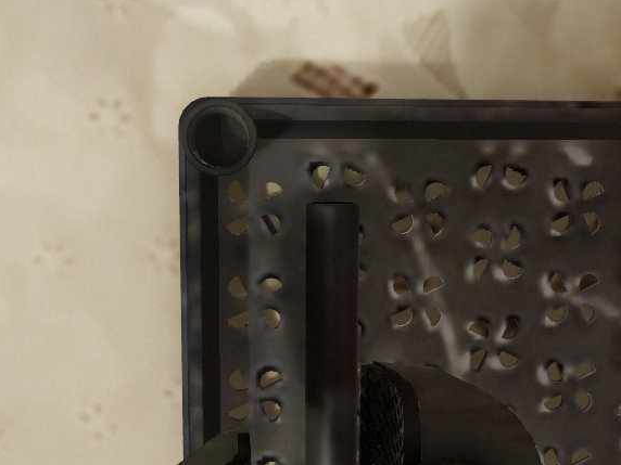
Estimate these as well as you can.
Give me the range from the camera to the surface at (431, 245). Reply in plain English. The z-distance from the camera to the surface at (431, 245) is 166 mm.
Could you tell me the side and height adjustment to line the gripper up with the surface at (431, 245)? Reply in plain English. Aligning the claw with the surface at (431, 245) in the gripper's frame takes 36 mm to the right and 41 mm up.
